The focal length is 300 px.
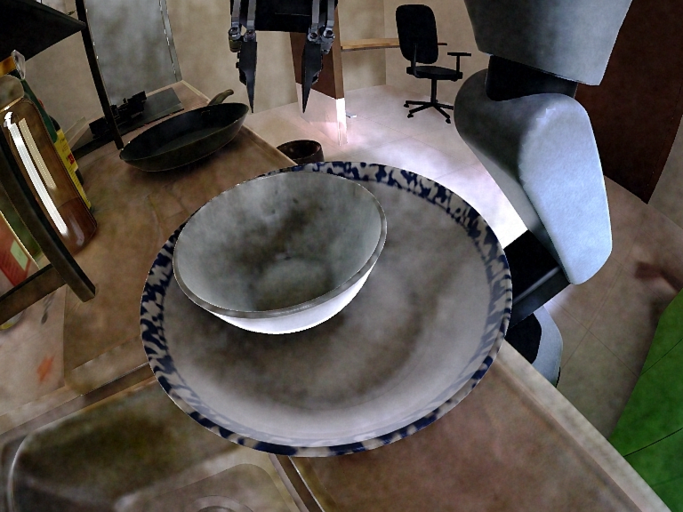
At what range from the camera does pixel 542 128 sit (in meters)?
0.256

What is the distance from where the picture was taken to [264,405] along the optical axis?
0.410ft

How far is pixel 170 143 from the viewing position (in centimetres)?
45.0

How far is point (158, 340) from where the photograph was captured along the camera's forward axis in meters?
0.115

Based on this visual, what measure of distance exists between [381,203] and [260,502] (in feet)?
1.065

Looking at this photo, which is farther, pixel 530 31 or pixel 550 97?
pixel 550 97

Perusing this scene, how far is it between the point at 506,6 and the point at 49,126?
0.543 meters

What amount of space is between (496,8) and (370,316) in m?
0.344

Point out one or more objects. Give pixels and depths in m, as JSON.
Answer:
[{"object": "small bowl", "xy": [266, 277], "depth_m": 0.191}, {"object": "black frying pan", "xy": [168, 140], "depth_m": 0.456}, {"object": "black metal shelf rack", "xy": [18, 193], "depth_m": 0.124}]

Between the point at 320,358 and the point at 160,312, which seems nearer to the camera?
the point at 160,312

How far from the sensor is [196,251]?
0.159 m

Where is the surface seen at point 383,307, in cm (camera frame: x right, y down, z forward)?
(2.5, 3.1, 17.8)

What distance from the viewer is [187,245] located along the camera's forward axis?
152 millimetres

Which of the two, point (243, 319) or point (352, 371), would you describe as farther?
point (352, 371)

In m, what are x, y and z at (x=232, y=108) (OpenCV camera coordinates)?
(-0.189, -0.255, 0.461)

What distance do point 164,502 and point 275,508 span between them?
140mm

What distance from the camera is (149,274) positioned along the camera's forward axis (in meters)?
0.136

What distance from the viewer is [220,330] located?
0.531 feet
